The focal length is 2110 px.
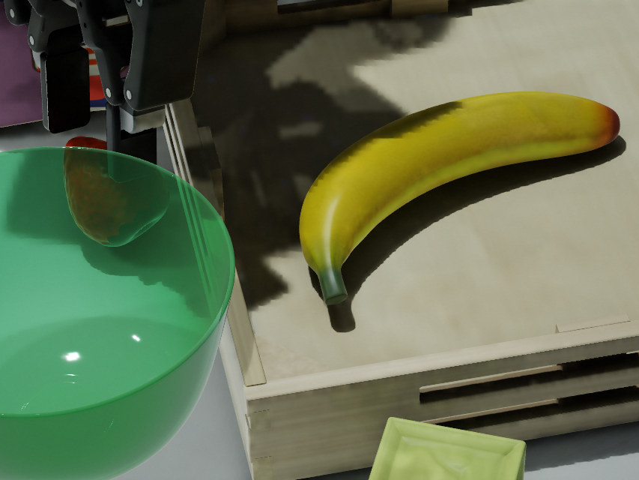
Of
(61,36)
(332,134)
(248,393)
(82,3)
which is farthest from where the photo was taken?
(332,134)

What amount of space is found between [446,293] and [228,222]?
10.9cm

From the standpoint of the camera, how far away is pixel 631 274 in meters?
0.933

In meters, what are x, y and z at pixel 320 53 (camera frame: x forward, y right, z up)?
(1.051, 0.001, 0.093)

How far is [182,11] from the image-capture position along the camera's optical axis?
847 mm

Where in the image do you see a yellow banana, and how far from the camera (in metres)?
(457, 148), 0.952 metres

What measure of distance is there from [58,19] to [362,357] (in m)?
0.200

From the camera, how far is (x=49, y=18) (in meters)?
0.920

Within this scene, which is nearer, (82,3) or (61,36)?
(82,3)

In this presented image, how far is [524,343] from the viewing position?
835mm

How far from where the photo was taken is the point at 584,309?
0.917m

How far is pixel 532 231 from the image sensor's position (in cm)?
95.4

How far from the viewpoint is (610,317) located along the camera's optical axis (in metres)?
0.846

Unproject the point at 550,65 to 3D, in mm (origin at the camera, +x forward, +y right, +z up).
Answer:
(1041, 115, 86)

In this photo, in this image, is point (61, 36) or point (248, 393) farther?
point (61, 36)

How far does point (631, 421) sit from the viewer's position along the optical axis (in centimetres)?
87.4

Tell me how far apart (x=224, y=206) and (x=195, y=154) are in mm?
53

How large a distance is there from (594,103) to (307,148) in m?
0.137
